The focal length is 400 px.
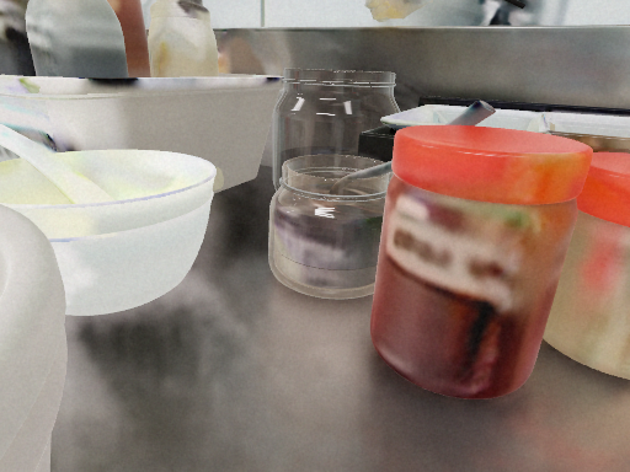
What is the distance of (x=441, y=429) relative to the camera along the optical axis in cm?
13.1

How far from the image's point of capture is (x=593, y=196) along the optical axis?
0.483ft

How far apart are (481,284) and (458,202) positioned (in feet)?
0.088

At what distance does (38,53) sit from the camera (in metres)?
0.236

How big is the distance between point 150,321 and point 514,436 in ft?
0.489

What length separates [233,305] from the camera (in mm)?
194

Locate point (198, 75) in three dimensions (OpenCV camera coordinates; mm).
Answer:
(-91, -125, 312)

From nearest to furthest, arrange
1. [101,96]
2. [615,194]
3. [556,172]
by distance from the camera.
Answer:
[556,172], [615,194], [101,96]

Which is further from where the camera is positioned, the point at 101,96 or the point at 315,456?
the point at 101,96

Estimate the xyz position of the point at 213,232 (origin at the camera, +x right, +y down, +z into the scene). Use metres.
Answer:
(-0.070, -0.002, 0.276)

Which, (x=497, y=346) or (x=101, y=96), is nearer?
(x=497, y=346)

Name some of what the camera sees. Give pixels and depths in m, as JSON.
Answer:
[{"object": "red capped jar", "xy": [474, 332], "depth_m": 0.130}, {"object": "spoon", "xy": [44, 162], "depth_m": 0.207}]

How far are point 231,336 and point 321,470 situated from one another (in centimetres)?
7.2

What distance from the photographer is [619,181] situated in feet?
0.453

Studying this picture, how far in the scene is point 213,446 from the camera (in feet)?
0.400

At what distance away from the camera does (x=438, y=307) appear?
0.431ft

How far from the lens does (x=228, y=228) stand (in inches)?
11.23

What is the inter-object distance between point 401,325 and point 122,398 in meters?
0.100
